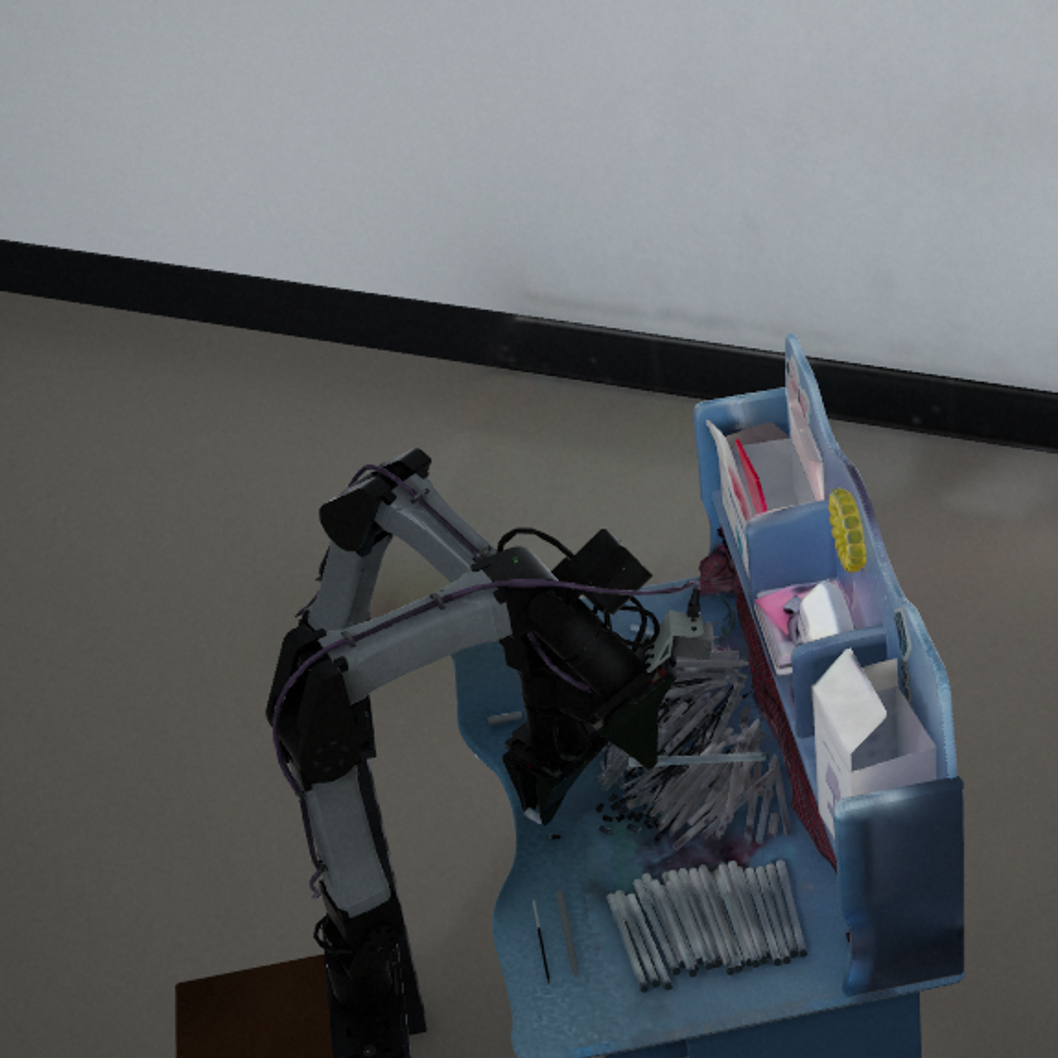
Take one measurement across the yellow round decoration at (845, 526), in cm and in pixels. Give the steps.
True span ≈ 9.3 cm
Opposite edges: (838, 488), (855, 571)
Apparent span = √((855 − 838)² + (571 − 488)²) = 85 px
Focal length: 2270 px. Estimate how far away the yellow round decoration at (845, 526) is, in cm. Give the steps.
Distance from the camera = focal length × true span ÷ apparent span = 2270 × 9.3 ÷ 85 = 248.4 cm
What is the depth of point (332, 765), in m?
2.202
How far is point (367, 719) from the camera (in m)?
2.808
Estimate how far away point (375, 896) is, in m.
2.338
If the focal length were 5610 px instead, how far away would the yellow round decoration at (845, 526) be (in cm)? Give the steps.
Distance from the camera = focal length × true span ÷ apparent span = 5610 × 9.3 ÷ 85 = 613.8 cm
